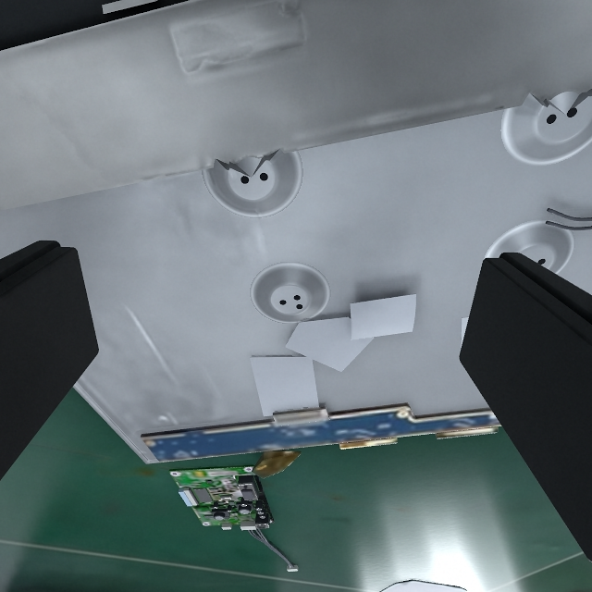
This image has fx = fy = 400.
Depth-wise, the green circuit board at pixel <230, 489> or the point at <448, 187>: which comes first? That would be the point at <448, 187>.
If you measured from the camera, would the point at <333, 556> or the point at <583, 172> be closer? The point at <583, 172> is closest.
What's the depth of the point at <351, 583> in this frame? 53.3 cm.
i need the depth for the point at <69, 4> It's 12.8 cm away.
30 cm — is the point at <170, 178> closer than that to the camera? yes
